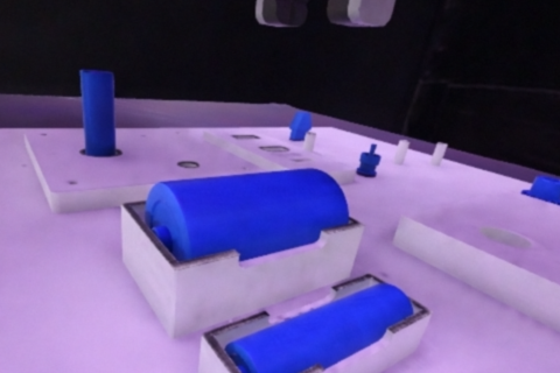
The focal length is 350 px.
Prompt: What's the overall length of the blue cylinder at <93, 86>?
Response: Looks like 1.6 inches.

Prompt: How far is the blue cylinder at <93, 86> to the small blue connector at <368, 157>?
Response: roughly 6.8 inches

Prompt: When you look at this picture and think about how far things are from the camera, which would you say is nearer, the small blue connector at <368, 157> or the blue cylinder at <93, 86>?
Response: Going with the blue cylinder.

